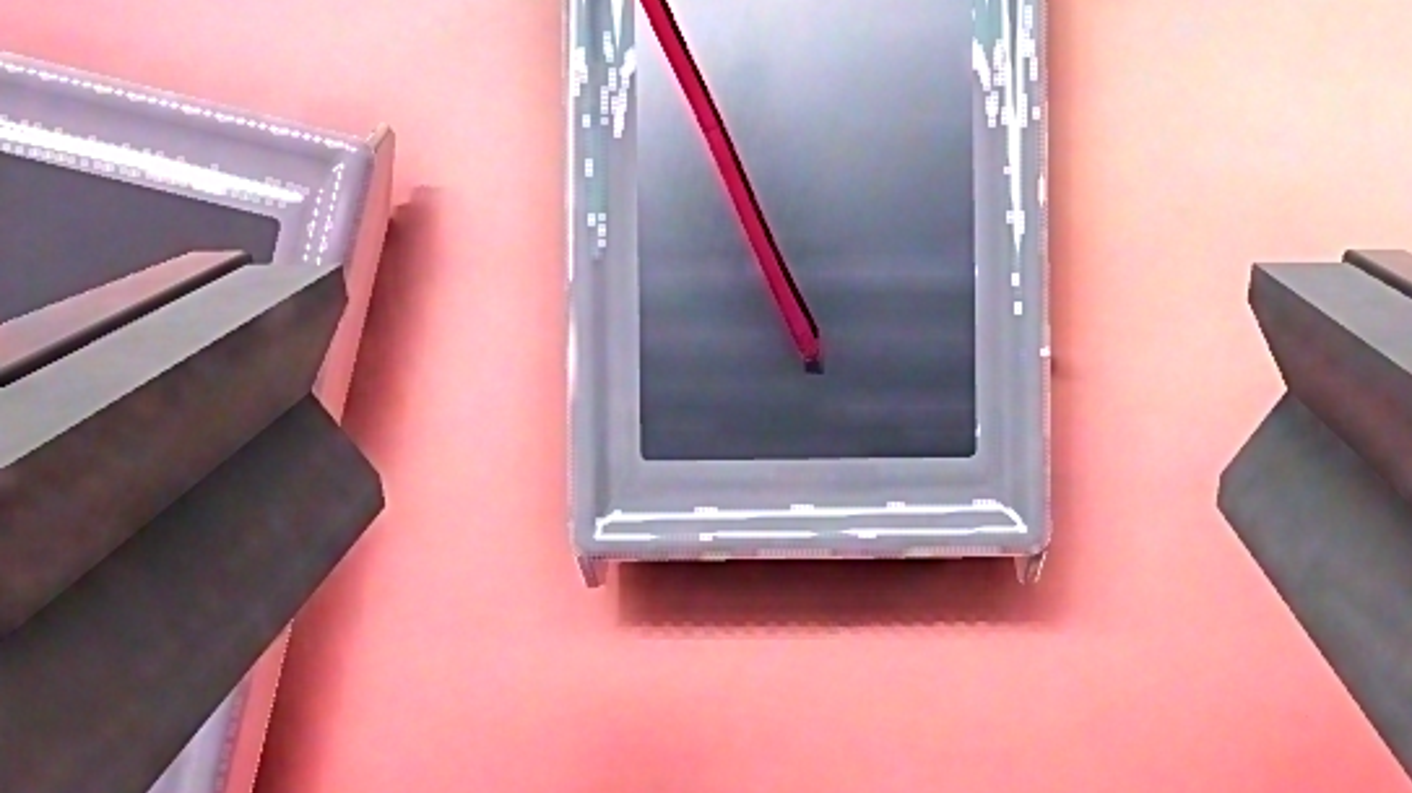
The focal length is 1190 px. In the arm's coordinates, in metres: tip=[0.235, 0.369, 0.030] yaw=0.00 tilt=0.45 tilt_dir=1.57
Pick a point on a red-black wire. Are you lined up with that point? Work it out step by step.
Red-black wire: pixel (773, 263)
Going straight down, the gripper lands at: (810, 400)
Gap right in the picture ~ -0.004 m
Gap up in the picture ~ 0.014 m
Picture right, in the arm's axes = (cos(yaw), sin(yaw)) = (cos(0.00), sin(0.00)) = (1.000, 0.000)
Picture up, in the arm's axes = (-sin(yaw), cos(yaw)) = (0.000, 1.000)
Move = gap right * picture right + gap up * picture up = -0.004 * (1.000, 0.000) + 0.014 * (0.000, 1.000) = (-0.004, 0.014) m
Target = tip + move = (0.235, 0.369) + (-0.004, 0.014) = (0.231, 0.383) m
Length of the move = sqrt((-0.004)**2 + 0.014**2) = 0.015 m
Lined up (within 0.02 m)? 0.015 < 0.02, so yes
